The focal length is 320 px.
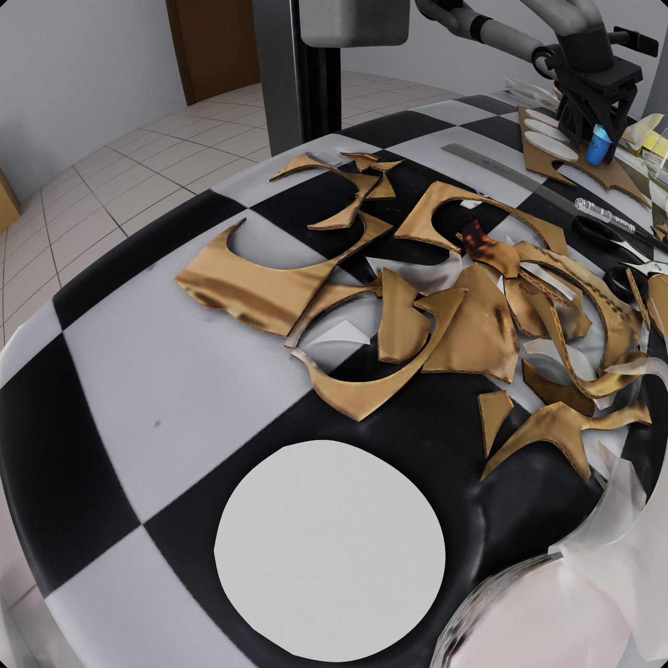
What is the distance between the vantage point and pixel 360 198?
191 millimetres

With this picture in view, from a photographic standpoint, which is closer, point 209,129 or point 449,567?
point 449,567

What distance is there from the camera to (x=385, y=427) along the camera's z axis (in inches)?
4.52

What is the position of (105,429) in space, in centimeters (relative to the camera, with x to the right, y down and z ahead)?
(-10.1, 4.2, 11.3)

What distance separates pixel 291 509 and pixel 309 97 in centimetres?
55.9

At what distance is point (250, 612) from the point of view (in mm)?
70

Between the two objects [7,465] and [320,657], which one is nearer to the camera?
[320,657]

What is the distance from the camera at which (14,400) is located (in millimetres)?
118

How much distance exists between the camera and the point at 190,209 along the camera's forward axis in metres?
0.20

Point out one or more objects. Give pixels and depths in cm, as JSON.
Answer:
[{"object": "curved cardboard scrap", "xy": [354, 403], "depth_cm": 11.7}, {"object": "blue cylindrical container", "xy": [597, 145], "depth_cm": 24.4}, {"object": "white disc", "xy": [366, 570], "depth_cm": 7.9}, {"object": "curved cardboard offcut", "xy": [363, 184], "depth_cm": 20.6}]

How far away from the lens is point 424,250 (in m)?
0.17

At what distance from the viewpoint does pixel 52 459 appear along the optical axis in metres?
0.10

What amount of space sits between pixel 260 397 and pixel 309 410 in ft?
0.07

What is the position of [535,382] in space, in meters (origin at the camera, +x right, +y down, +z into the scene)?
(0.087, 0.021, 0.119)

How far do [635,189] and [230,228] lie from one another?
18.17 inches

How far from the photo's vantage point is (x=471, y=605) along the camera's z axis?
6.8cm

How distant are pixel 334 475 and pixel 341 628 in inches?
2.04

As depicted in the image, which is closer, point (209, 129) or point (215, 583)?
point (215, 583)
